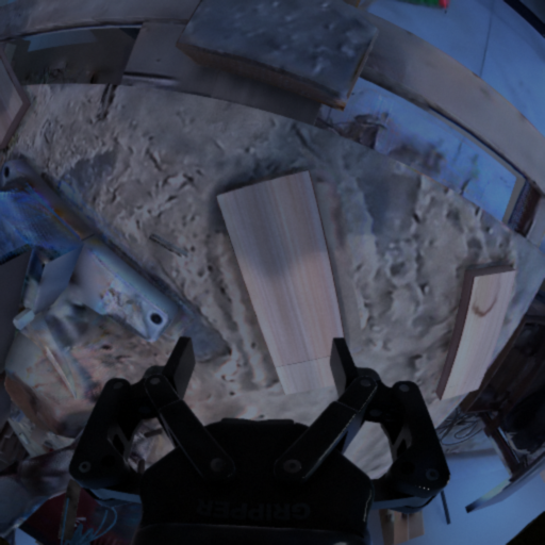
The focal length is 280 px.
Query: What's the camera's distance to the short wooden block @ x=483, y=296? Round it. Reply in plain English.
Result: The short wooden block @ x=483, y=296 has a depth from the camera of 0.25 meters.
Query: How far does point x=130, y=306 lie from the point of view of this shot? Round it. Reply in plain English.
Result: Looking through the camera, point x=130, y=306 is about 0.25 meters away.
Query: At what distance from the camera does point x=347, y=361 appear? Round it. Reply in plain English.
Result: The camera is separated from point x=347, y=361 by 0.14 meters.
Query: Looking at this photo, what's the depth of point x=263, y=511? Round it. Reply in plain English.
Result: The range from the camera to point x=263, y=511 is 0.06 meters.
